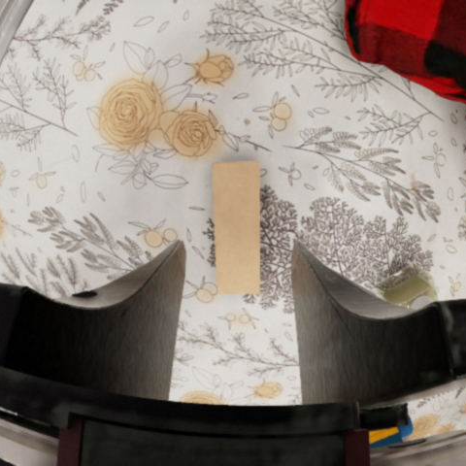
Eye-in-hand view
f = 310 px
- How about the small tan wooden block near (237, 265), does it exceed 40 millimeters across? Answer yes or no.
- no
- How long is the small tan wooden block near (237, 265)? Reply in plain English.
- The object referred to as the small tan wooden block near (237, 265) is roughly 75 millimeters long.
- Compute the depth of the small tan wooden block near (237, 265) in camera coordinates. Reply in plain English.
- The z-distance from the camera to the small tan wooden block near (237, 265) is 176 millimeters.
